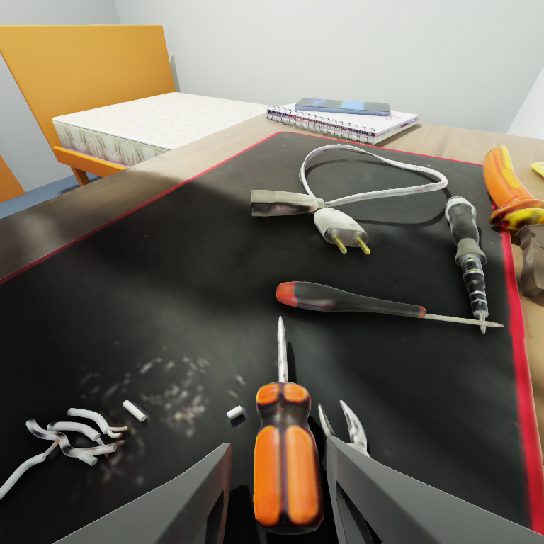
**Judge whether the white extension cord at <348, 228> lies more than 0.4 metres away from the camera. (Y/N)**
N

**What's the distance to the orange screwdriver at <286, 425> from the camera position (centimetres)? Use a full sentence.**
Looking through the camera, the orange screwdriver at <286, 425> is about 9.7 centimetres away.

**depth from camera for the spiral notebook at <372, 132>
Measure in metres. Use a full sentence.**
The z-distance from the camera to the spiral notebook at <372, 132> is 0.381 metres.

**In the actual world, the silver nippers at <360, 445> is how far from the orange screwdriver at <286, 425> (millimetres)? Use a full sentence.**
A straight line from the silver nippers at <360, 445> to the orange screwdriver at <286, 425> would be 33 millimetres long.

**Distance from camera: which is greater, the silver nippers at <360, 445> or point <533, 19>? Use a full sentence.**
Between point <533, 19> and the silver nippers at <360, 445>, the one that lies farther from the camera is point <533, 19>.

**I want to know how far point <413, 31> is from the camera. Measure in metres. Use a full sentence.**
The camera is separated from point <413, 31> by 1.277 metres.

